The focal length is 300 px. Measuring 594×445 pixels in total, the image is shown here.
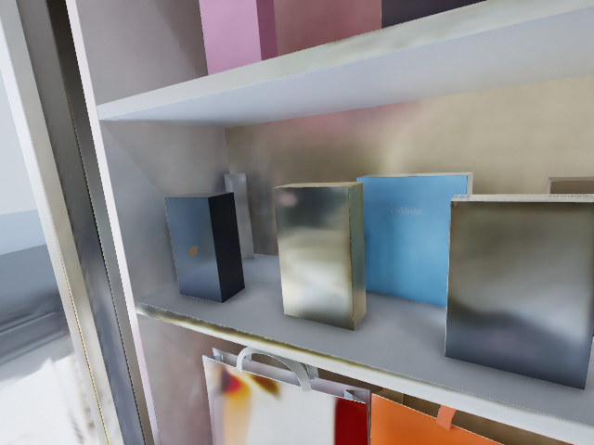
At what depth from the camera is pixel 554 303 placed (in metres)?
0.191

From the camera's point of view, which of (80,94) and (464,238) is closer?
(464,238)

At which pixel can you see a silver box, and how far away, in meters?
[497, 284], 0.204 meters

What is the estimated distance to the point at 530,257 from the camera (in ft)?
0.629

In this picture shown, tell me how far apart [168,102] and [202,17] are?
12.8cm

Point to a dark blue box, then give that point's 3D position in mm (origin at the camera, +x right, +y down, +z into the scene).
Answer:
(203, 259), at (-109, 43, 348)

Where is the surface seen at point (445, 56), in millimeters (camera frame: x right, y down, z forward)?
(95, -107, 191)

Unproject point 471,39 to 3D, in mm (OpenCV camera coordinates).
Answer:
(97, -101, 164)

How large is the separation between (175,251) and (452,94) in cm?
37.3

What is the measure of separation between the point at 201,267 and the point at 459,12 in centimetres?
32.4

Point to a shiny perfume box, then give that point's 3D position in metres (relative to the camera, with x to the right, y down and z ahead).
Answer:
(332,269), at (0.033, 0.043, 0.273)

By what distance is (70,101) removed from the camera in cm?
37.3

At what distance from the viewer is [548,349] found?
19.8cm

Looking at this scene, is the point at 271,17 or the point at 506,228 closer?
the point at 506,228

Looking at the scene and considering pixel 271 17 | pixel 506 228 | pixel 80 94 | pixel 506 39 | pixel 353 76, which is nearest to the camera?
pixel 506 39

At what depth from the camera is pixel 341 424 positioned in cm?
33.2

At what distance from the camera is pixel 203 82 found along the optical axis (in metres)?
0.248

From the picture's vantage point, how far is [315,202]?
10.51 inches

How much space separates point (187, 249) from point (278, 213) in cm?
13.8

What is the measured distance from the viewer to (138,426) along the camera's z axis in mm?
481
